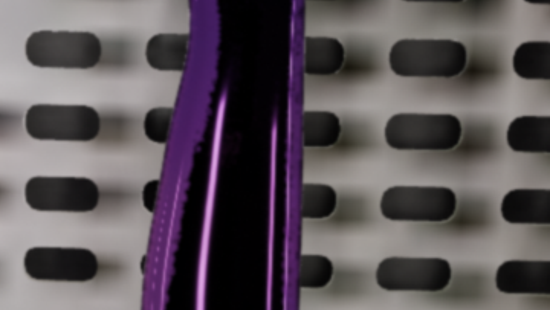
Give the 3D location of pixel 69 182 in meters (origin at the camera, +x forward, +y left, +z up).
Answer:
(0.152, 0.028, -0.004)

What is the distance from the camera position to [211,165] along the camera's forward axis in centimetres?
13.7

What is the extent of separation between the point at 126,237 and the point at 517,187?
0.052 metres

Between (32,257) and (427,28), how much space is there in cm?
6.1

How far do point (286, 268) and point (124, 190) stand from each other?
25 millimetres

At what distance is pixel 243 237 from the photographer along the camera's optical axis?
0.138m

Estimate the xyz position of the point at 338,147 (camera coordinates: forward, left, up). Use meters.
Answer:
(0.149, -0.008, 0.001)

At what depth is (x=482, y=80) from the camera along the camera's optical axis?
0.148 metres

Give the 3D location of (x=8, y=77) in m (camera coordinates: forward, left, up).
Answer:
(0.147, 0.035, 0.010)

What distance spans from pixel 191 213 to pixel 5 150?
2.9 centimetres

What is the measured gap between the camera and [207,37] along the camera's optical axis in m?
0.136

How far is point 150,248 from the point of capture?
0.139 meters

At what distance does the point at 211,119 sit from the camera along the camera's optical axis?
136 mm

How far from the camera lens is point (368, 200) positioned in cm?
15.0

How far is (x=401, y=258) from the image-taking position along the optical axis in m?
0.155

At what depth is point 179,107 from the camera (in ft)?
0.449
